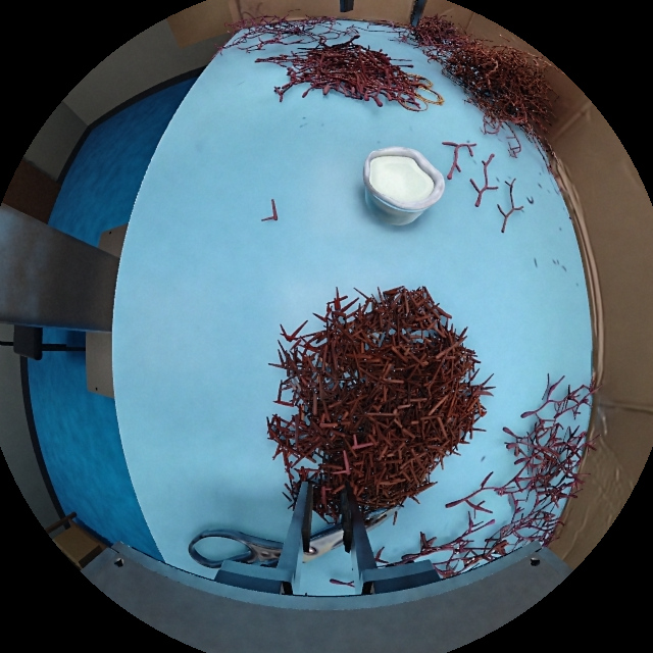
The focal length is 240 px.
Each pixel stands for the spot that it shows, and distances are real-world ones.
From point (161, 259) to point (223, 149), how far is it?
4.72 inches

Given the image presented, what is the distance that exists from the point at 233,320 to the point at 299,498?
0.123m

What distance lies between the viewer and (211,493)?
148 mm

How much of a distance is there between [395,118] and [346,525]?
32.8cm

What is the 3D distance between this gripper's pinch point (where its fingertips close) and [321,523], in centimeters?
4.9

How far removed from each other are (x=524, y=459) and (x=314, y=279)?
249 mm

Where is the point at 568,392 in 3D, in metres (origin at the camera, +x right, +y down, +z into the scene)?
(0.247, 0.067, 0.148)

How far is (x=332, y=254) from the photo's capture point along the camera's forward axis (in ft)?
0.529

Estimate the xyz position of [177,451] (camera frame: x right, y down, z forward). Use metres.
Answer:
(-0.122, 0.102, 0.150)

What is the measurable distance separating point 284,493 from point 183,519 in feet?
0.392

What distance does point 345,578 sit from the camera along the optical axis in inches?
5.51

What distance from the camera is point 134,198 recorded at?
956mm

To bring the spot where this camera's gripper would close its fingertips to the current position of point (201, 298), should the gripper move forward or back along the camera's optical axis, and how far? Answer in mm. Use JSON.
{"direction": "forward", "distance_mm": 27}

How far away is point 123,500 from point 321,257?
1.827 metres

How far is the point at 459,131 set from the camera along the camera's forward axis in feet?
0.568

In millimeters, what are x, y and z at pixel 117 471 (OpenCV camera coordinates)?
(-1232, 859, 839)

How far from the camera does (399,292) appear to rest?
152mm

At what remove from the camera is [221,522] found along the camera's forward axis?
0.145 m

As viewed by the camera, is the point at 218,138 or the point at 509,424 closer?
the point at 509,424

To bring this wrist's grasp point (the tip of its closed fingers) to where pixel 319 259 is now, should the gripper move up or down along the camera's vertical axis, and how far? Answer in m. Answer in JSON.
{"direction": "up", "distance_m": 0.158}

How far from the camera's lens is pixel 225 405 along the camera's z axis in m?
0.154

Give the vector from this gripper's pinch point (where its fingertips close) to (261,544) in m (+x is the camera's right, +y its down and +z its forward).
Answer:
(-0.054, 0.069, 0.003)

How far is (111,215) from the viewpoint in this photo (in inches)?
37.46
